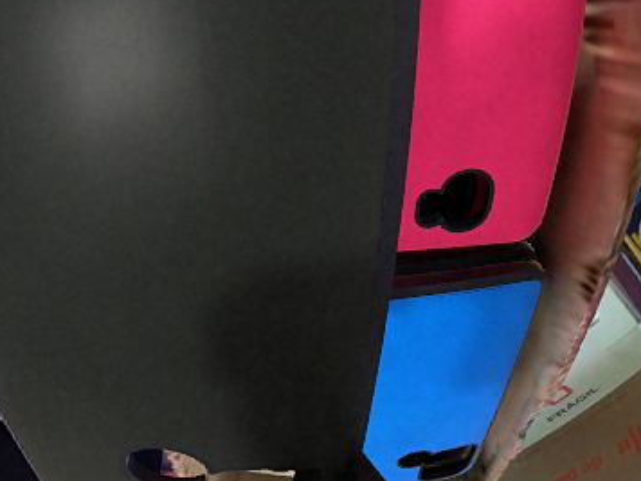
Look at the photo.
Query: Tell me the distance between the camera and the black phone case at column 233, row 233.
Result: 61 millimeters
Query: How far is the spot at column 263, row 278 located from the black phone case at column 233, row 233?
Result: 8 millimeters
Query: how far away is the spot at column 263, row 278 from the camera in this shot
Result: 65 millimeters
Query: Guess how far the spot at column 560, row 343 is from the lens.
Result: 185 millimeters
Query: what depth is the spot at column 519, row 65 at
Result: 135 millimeters
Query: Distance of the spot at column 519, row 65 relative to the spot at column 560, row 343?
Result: 112 millimeters
